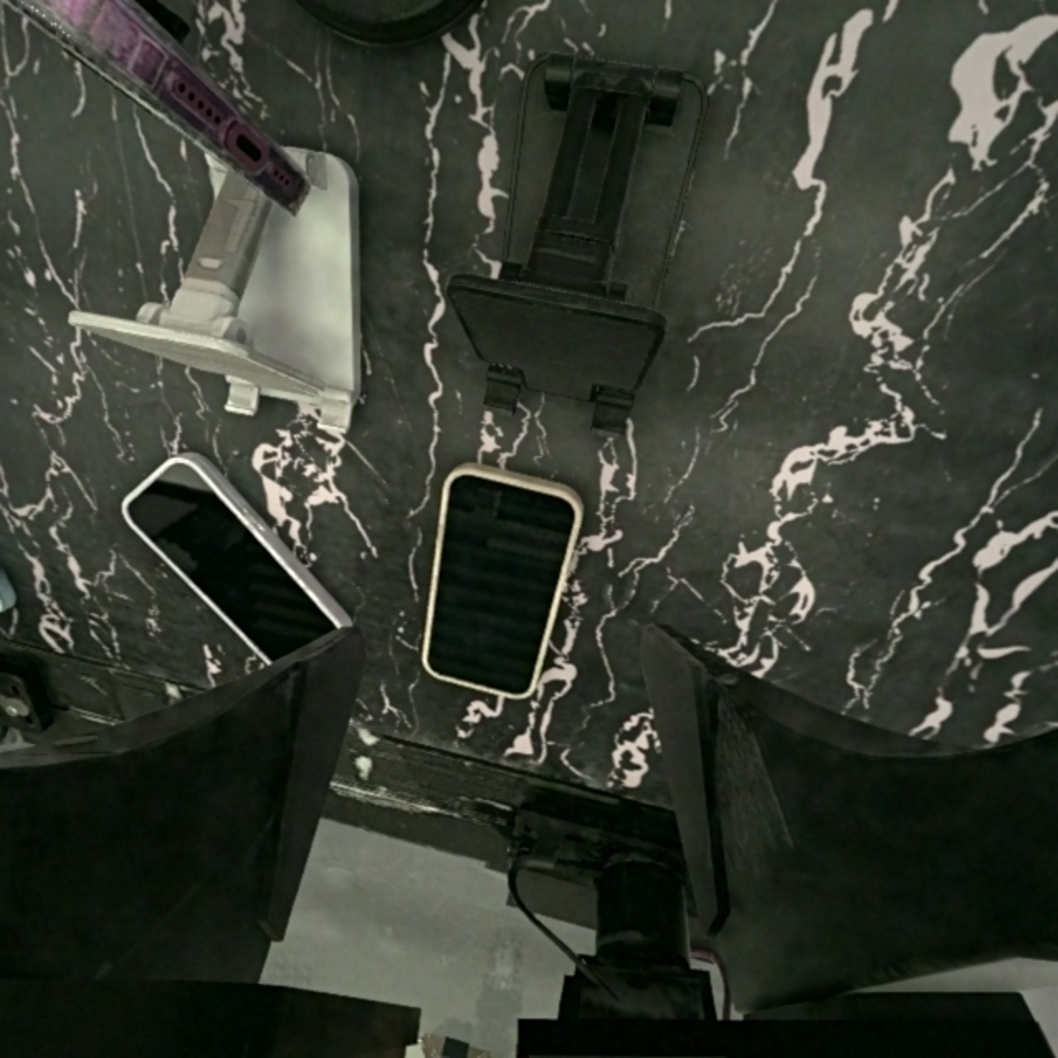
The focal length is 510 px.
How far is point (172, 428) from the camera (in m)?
0.303
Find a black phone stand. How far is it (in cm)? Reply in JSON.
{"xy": [615, 200], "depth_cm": 16.9}
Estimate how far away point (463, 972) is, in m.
0.543
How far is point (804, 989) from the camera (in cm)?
7.1
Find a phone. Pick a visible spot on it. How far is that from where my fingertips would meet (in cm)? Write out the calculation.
Where the fingertips would meet: pixel (504, 616), depth ≈ 14.0 cm
Phone: pixel (536, 519), depth ≈ 27.7 cm
Ahead = object depth - fingertip depth = 27.7 - 14.0 = 13.7 cm
Right of the fingertips ≈ 1.1 cm
Down from the fingertips ≈ -2.9 cm
Distance = √(ahead² + right² + down²) = √(13.7² + 1.1² + (-2.9)²) = 14.0 cm
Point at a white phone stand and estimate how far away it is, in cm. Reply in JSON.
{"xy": [258, 268], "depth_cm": 24.4}
